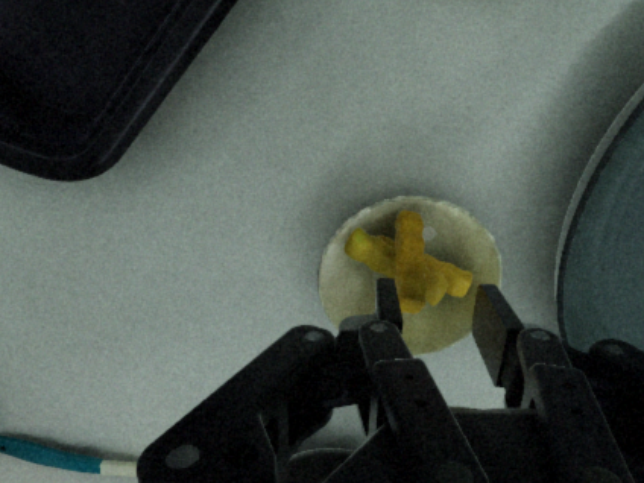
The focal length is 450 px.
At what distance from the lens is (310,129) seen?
212 mm

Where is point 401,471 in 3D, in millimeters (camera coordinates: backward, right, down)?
(-78, 15, 42)

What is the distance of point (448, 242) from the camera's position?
8.75 inches

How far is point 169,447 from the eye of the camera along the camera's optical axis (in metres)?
0.083

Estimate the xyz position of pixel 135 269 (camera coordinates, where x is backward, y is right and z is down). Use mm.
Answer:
(-251, -98, 16)

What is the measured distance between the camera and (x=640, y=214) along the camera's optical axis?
8.11 inches

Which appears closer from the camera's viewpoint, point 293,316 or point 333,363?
point 333,363

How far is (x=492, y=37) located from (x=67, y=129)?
0.182 meters

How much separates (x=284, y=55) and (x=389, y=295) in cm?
11.4

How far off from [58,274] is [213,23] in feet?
0.534

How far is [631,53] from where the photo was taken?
0.613 feet

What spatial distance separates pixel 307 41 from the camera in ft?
0.649

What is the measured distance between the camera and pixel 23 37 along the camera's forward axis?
0.205 meters

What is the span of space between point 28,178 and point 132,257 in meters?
0.057

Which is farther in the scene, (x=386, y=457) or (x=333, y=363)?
(x=333, y=363)

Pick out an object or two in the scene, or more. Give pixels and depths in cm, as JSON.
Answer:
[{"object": "toy fry", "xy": [416, 281], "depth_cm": 18.7}]

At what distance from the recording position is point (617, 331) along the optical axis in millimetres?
233

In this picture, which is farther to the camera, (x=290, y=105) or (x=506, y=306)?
(x=290, y=105)
